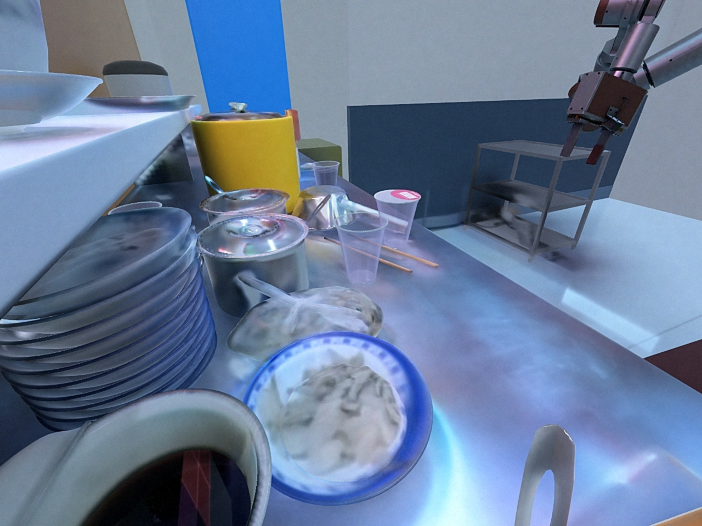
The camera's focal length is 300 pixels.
farther from lens, the point at (185, 425) or the clear plastic cup located at (398, 227):
the clear plastic cup located at (398, 227)
d(the dish located at (54, 94), the point at (166, 313)):
17.3 cm
Euclidean the point at (618, 94)–the clear plastic cup located at (398, 227):
56.1 cm
the point at (33, 53) → the point at (320, 460) length:
35.0 cm
measured depth of the point at (320, 460):
25.4 cm
